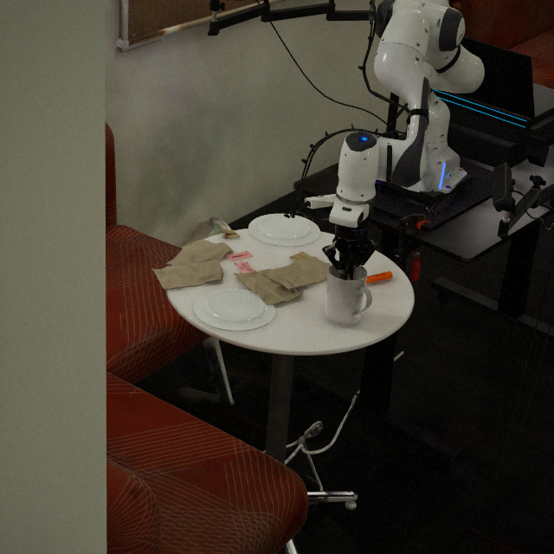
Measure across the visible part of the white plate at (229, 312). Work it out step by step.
Actual size ≈ 18.9 cm
Opposite edges: (193, 309), (275, 309)
Size in the image = 275 − 193 = 82 px
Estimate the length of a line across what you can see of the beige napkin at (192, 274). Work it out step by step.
Actual size ≈ 16.1 cm
Opposite edges: (158, 279), (222, 270)
Size in the image = √((222 − 158)² + (279 − 270)²) = 65 px
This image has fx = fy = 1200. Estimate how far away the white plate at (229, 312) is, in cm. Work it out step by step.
Depth = focal length × actual size / size in the image = 1200 × 18.9 / 82 = 276.6 cm
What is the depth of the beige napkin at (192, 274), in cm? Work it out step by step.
Depth = focal length × actual size / size in the image = 1200 × 16.1 / 65 = 297.2 cm
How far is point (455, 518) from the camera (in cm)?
333.9
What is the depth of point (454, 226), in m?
3.228
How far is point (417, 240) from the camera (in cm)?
315.7
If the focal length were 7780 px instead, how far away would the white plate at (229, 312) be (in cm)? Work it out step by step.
Depth = focal length × actual size / size in the image = 7780 × 18.9 / 82 = 1793.2 cm
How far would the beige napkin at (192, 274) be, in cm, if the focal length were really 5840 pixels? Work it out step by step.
Depth = focal length × actual size / size in the image = 5840 × 16.1 / 65 = 1446.5 cm
